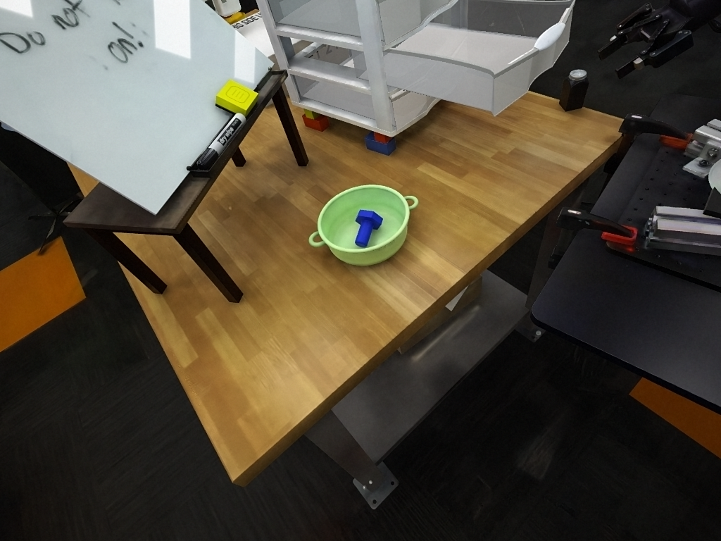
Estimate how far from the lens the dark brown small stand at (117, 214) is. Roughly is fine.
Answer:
53cm.
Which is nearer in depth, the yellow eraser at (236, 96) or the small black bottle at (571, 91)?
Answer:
The yellow eraser.
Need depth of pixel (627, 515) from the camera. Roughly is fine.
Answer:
93cm.
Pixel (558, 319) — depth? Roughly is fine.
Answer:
52cm.
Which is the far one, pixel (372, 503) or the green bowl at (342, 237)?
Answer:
Pixel (372, 503).
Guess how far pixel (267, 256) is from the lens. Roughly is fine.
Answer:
70cm.
